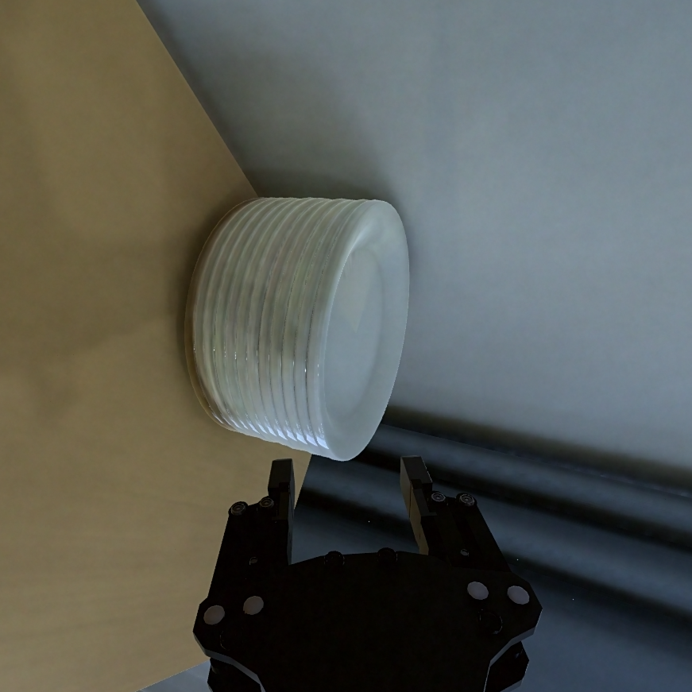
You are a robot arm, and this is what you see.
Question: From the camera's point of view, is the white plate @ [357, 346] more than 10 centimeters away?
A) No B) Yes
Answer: B

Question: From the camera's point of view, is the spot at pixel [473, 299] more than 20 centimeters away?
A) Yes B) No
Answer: A

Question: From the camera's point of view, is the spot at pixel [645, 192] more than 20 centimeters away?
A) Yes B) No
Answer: A

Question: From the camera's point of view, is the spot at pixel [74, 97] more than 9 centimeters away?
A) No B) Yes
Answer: B

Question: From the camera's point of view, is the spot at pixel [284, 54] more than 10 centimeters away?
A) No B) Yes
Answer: B

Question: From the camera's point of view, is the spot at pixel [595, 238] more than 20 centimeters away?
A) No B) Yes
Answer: B

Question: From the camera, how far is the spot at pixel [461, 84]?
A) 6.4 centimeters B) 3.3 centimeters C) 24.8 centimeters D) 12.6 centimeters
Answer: C

